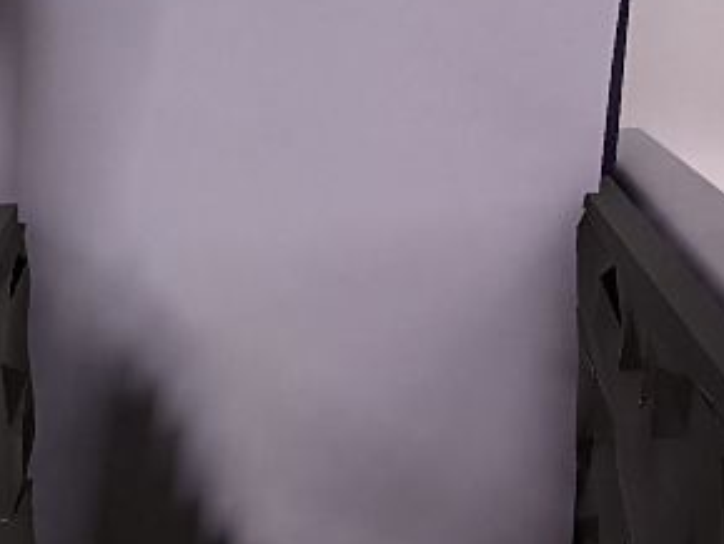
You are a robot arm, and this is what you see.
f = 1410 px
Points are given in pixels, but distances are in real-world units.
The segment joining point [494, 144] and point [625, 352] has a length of 0.6 in.
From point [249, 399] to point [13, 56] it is 0.9 in.
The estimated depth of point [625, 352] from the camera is 2.5 in.
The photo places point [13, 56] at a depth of 2.9 in.
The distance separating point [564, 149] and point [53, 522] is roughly 1.3 in.
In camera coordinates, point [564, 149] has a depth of 3.0 in.
